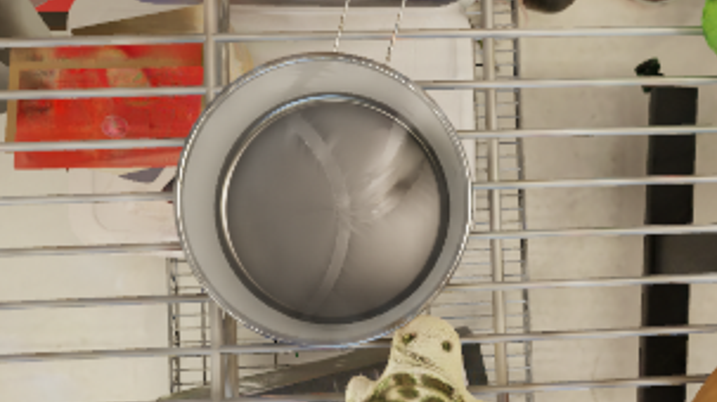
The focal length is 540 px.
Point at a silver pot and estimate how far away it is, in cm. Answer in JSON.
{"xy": [287, 225], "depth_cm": 20.3}
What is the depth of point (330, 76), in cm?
19.0
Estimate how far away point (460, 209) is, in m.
0.186
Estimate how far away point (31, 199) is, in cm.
20.1
